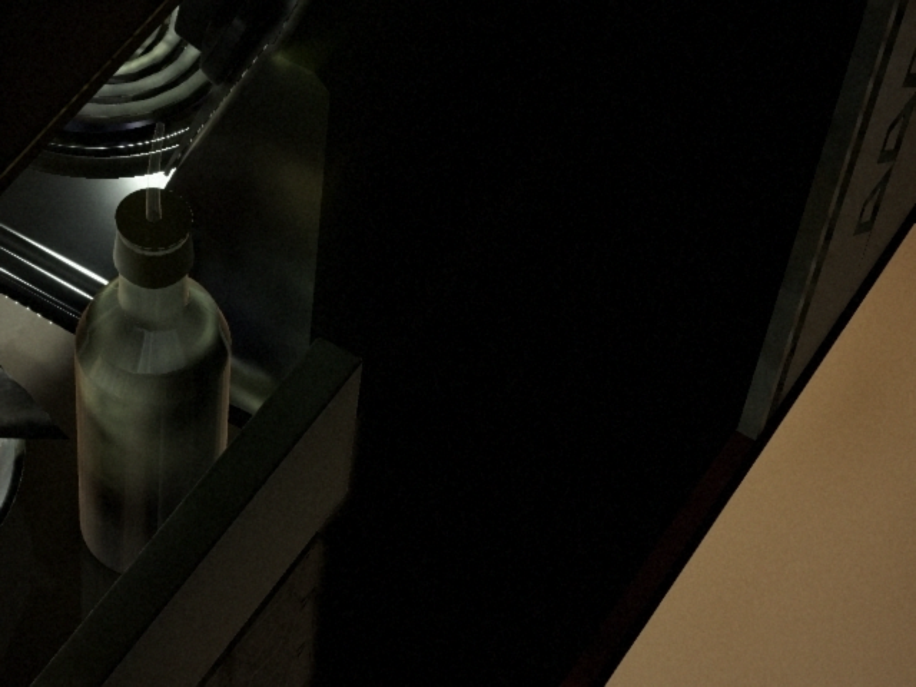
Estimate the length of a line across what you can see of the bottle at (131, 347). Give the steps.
Actual size ≈ 6.3 cm
Endpoints: (74, 347), (230, 347)
Size in pixels = 230 - 74 = 156 px
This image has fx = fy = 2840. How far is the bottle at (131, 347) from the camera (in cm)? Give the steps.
Distance = focal length · actual size / size in pixels = 2840 · 6.3 / 156 = 114.7 cm
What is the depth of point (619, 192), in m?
1.604
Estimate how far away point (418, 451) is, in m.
1.485
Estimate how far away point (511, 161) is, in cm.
138.8
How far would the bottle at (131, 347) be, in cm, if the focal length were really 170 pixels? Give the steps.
Distance = focal length · actual size / size in pixels = 170 · 6.3 / 156 = 6.9 cm
